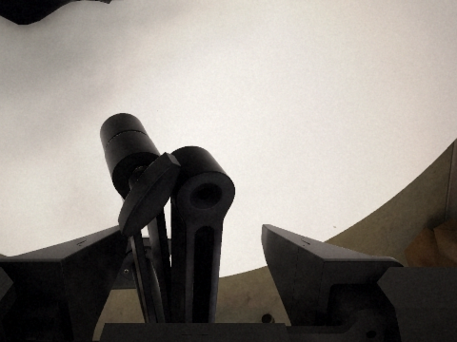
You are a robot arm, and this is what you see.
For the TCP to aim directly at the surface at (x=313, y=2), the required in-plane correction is 0.12m to the right and 0.13m up.
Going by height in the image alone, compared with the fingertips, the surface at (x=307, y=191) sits higher.
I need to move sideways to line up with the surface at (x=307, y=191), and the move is 0.16m to the right.
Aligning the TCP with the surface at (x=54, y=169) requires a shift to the left.
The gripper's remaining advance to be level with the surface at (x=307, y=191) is 0.30m.
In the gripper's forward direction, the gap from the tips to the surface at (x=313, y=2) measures 0.25m.
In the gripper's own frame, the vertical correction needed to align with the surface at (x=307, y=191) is 0.11m down.
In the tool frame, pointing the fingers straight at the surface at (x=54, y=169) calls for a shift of 0.15m to the left and 0.03m down.
